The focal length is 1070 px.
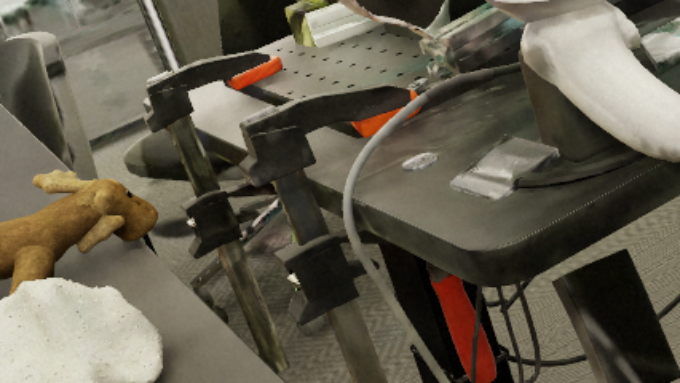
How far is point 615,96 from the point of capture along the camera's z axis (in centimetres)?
46.0

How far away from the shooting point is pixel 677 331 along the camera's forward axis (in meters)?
1.941

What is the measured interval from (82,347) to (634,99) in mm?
464

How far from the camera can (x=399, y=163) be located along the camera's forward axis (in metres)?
0.574

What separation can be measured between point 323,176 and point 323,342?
182.2 cm

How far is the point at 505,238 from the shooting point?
17.44 inches

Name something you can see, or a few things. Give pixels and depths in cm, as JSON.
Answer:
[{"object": "white vr controller", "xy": [648, 117], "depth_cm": 45.3}, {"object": "brown plush animal", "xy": [75, 213], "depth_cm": 103.9}]

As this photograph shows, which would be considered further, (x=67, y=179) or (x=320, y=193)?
(x=67, y=179)

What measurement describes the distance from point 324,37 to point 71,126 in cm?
157.3

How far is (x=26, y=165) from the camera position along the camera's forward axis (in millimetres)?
1592

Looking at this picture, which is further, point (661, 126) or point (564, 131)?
point (564, 131)

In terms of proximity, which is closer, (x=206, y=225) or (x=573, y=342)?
(x=206, y=225)

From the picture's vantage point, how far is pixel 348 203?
550mm

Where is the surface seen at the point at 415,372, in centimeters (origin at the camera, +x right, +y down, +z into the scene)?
(15.1, 36.2, 212.7)

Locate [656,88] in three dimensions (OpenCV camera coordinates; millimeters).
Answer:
(137, -44, 457)

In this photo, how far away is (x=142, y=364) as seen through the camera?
2.548 feet

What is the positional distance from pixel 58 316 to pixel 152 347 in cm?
7.3

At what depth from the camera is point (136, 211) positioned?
42.15 inches
